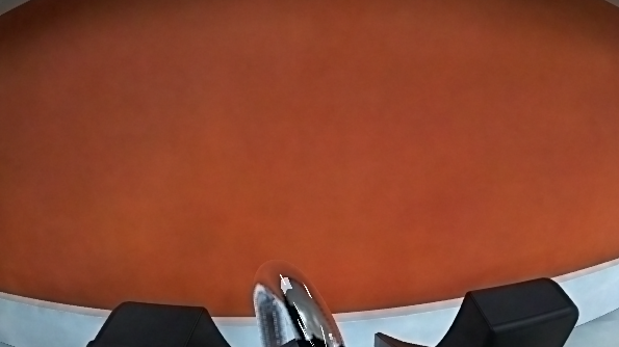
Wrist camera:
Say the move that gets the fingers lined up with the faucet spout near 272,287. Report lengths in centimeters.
Left: 3.2 cm, up: 2.8 cm.
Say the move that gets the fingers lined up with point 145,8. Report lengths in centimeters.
Left: 16.7 cm, up: 18.9 cm.
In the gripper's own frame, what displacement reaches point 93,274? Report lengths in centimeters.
Left: 27.7 cm, down: 7.8 cm, forward: 13.0 cm.
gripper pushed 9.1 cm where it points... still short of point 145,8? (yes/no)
Yes.
